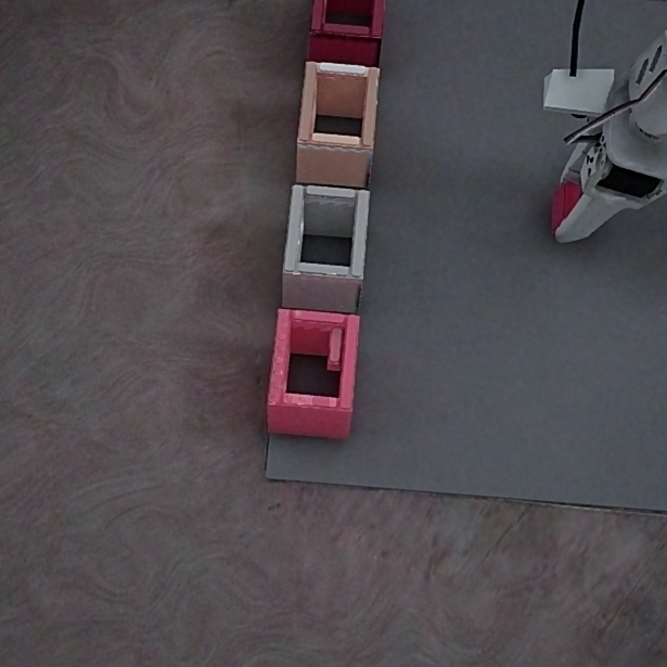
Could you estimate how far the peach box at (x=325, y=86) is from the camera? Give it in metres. Around 0.846 m
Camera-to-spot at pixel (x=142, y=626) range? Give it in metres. Around 0.731 m
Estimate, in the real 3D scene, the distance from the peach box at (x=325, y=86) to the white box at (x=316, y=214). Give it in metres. Around 0.094 m
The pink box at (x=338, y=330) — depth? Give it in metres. Around 0.761 m
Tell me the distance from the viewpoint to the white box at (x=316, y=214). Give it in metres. Around 0.813 m
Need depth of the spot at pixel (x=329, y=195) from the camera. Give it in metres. Around 0.793 m
